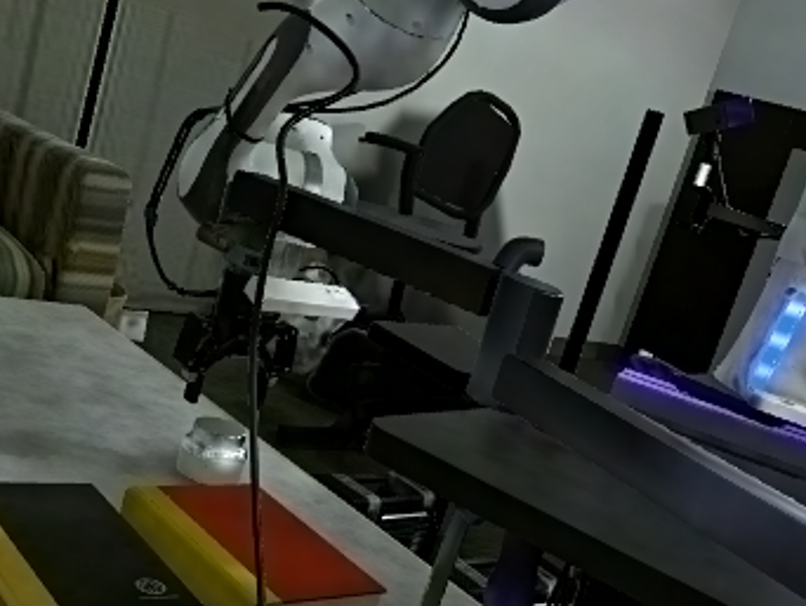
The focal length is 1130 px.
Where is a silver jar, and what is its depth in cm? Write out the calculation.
Location: (222, 460)
Edges: (179, 453), (242, 470)
Apparent span = √((242 - 179)² + (470 - 453)²) = 65 px
Actual span ≈ 7.7 cm
Depth = focal length × actual span / apparent span = 1130 × 7.7 / 65 = 133.9 cm
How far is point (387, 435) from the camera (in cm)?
73.4
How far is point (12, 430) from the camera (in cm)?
131.0
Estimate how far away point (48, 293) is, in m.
2.294
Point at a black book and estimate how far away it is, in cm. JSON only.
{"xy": [43, 595], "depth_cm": 89.4}
